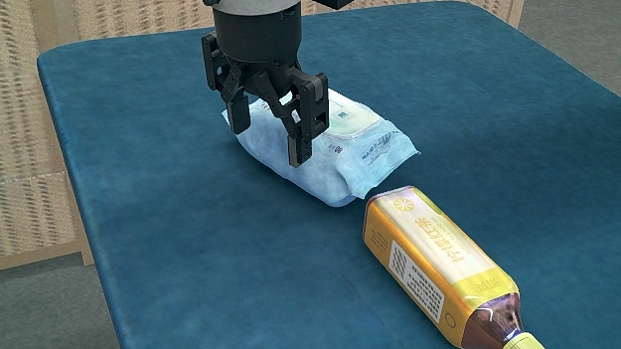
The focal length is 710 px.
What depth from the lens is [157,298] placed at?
2.004 ft

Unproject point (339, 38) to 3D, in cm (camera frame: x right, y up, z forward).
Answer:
(4.3, 20.4, 106.8)

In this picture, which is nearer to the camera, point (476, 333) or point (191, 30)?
point (476, 333)

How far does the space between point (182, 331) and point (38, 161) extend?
3.371ft

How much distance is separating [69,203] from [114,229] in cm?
96.1

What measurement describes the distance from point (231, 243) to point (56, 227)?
1.048 meters

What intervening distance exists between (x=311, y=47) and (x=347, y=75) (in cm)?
9.5

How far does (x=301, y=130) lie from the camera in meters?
0.644

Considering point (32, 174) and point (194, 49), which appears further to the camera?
point (32, 174)

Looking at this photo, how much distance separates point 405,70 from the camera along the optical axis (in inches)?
39.19

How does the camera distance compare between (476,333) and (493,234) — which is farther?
(493,234)

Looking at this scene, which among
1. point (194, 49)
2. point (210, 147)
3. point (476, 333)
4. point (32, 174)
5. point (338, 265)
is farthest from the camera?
point (32, 174)

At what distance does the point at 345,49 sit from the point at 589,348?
58.0 cm

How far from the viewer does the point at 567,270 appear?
0.673 m

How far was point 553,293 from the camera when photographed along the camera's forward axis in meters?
0.647

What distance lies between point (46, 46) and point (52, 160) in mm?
262

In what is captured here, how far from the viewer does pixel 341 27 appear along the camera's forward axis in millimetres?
1101

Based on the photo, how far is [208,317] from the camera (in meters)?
0.597

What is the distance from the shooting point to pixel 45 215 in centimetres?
156.8

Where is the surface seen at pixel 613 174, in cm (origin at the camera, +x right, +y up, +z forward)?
(34.5, 0.0, 81.3)

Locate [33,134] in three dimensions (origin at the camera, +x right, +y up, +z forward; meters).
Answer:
(-0.562, 0.081, 1.448)

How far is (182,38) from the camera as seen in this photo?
103.4 centimetres

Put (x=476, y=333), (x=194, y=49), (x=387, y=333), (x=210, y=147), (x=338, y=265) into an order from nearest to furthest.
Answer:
(x=476, y=333), (x=387, y=333), (x=338, y=265), (x=210, y=147), (x=194, y=49)
